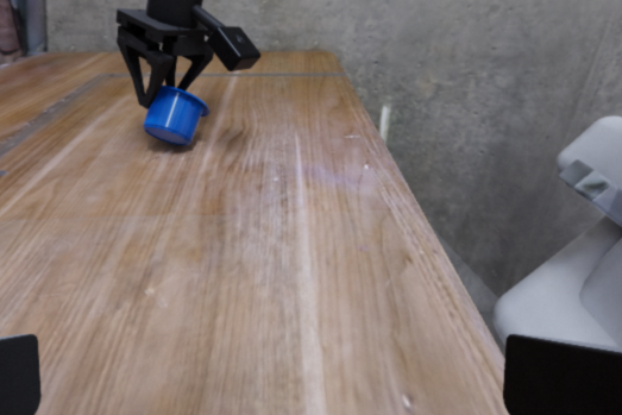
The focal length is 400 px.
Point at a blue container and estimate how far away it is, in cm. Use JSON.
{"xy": [178, 113], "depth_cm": 45.9}
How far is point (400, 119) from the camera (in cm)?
107.1
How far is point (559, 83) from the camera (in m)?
1.01
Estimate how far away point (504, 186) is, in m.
1.15
